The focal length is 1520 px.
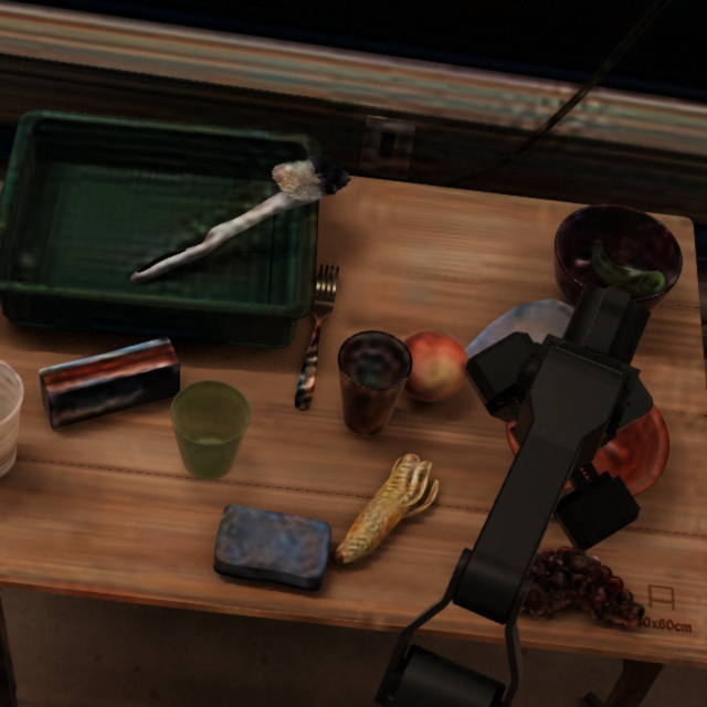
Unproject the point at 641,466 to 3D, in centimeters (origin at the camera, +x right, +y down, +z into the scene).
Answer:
(29.3, 11.5, 154.8)

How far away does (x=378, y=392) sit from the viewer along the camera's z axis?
1.499 m

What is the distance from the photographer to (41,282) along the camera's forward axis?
5.401 feet

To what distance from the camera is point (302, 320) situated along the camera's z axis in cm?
167.1

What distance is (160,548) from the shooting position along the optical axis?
1.481 meters

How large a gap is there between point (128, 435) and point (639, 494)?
0.517m

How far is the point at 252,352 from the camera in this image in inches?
64.45

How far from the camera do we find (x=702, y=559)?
1.530 meters

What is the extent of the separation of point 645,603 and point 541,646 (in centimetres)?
11.6

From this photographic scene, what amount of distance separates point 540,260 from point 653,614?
460mm

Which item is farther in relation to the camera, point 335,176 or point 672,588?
point 335,176

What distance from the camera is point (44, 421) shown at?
1558mm

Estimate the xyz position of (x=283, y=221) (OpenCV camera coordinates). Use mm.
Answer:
(-80, -151, 1741)

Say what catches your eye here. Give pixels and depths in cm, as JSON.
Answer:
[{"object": "dark purple grapes", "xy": [570, 557], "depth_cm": 150.1}, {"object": "green cup", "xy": [202, 445], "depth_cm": 146.1}, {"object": "dark cup", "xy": [370, 352], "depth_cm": 156.0}, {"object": "white brush", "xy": [307, 173], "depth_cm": 166.3}, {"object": "blue grey sponge", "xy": [273, 540], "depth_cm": 146.6}, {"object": "metal fork", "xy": [327, 306], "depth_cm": 168.1}]

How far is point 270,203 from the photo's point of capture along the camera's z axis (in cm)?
165.9

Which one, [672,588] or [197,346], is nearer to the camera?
[672,588]

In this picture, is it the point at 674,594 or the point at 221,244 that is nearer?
the point at 674,594

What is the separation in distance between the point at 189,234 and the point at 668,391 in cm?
55.8
